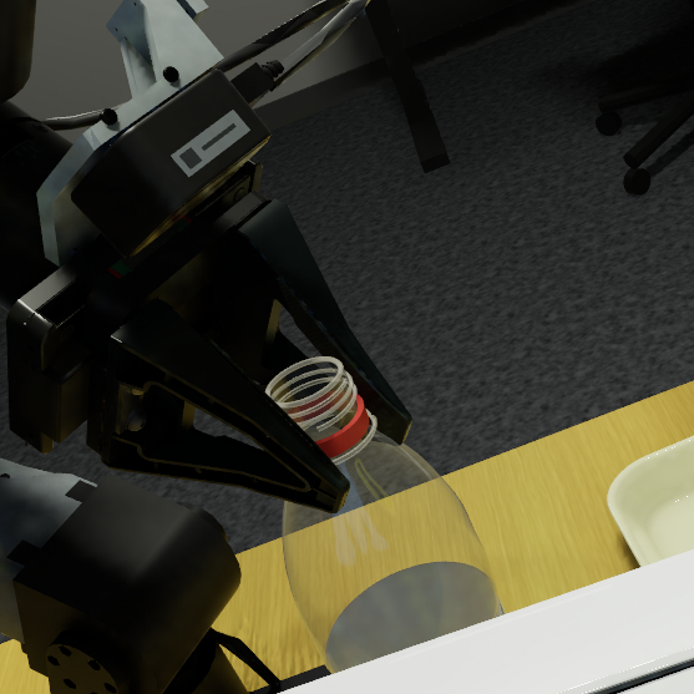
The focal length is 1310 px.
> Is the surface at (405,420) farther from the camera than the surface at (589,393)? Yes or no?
no
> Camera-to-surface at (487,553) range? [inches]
~26.9 inches
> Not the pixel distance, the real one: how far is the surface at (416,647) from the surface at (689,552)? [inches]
~2.2 inches
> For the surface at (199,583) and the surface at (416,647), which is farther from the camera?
the surface at (199,583)
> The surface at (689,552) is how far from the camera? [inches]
~9.7 inches
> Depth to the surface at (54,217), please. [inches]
~14.8 inches
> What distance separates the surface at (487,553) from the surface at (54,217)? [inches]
~14.8 inches
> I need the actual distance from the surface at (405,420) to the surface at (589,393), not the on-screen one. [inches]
~70.5 inches
